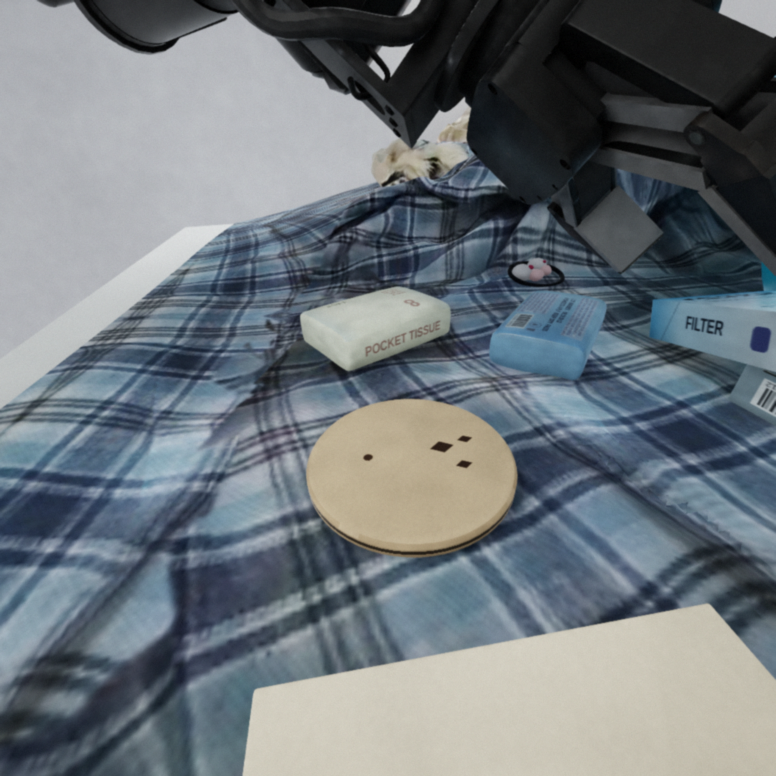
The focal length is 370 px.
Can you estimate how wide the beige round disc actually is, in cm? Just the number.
6.7
